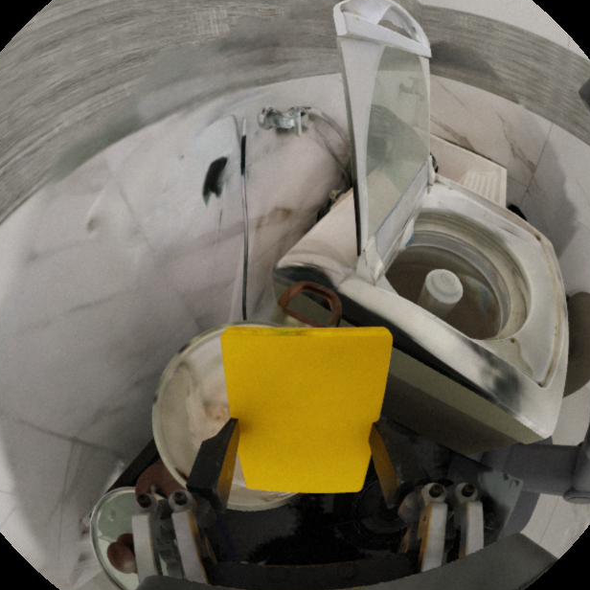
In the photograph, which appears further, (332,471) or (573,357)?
(573,357)

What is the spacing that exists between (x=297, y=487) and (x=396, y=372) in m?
0.293

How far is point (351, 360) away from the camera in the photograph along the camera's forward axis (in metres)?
0.108

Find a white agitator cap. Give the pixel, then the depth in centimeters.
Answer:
(442, 283), 52.4 centimeters

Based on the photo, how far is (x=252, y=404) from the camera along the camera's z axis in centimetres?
11.8

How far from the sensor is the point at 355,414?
11.5cm

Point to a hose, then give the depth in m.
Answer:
(314, 111), 0.387 m

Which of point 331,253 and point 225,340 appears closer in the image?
point 225,340

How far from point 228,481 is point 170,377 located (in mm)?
208

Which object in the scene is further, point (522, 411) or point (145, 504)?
point (522, 411)

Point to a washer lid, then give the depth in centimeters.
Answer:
(388, 80), 23.8 centimeters

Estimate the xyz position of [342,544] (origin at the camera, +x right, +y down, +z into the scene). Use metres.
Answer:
(0.065, 0.335, 0.231)

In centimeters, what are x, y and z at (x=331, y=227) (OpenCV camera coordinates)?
(6.3, -11.5, 43.3)

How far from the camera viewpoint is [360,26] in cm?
14.7

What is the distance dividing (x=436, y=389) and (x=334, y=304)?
0.728 ft

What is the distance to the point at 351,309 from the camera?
13.98 inches

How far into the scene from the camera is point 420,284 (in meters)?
0.834

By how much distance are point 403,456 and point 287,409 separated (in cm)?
5.8

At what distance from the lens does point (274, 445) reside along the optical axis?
124mm

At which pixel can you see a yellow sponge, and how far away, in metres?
(281,395), 0.115 metres

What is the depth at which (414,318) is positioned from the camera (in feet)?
1.071
